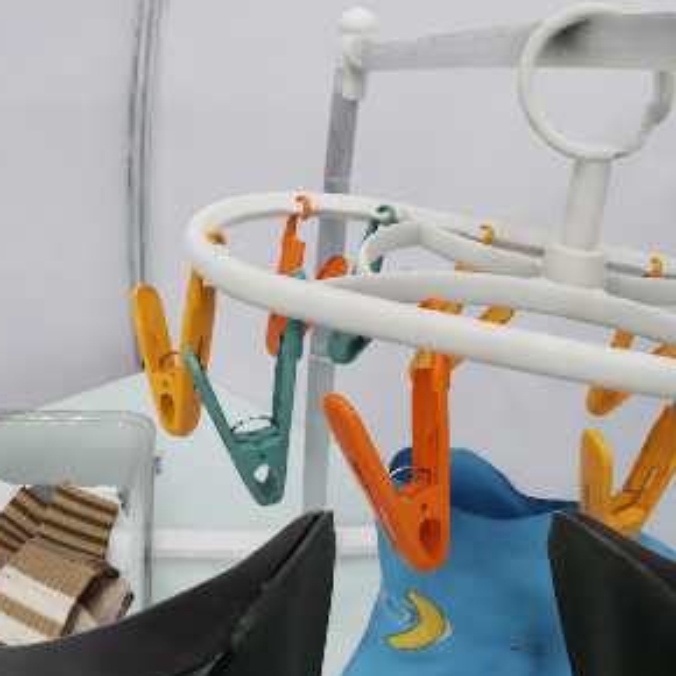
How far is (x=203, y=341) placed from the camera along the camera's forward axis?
22.5 cm

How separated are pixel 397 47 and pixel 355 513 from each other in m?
0.520

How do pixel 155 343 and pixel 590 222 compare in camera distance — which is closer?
pixel 590 222

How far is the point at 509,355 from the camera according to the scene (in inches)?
6.41

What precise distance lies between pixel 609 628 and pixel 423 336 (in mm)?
104

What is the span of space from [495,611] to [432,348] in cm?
13.6

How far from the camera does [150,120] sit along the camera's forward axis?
0.882 m

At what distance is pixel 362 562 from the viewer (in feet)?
1.959

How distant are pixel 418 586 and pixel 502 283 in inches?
5.48

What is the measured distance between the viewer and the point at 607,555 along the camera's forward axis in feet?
0.266

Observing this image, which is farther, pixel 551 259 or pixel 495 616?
pixel 495 616

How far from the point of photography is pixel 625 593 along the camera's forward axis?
73 mm

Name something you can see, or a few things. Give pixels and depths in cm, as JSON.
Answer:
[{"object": "brown striped sock", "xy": [22, 607], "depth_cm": 41.5}, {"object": "white hanger", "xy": [583, 280], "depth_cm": 19.8}]

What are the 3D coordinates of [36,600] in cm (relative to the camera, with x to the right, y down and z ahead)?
(-25.5, 22.5, 42.1)

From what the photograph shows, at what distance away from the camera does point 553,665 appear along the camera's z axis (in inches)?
8.68

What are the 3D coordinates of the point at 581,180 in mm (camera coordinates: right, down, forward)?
(85, -54, 188)

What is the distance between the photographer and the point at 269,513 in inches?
26.17

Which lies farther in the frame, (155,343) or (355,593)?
(355,593)
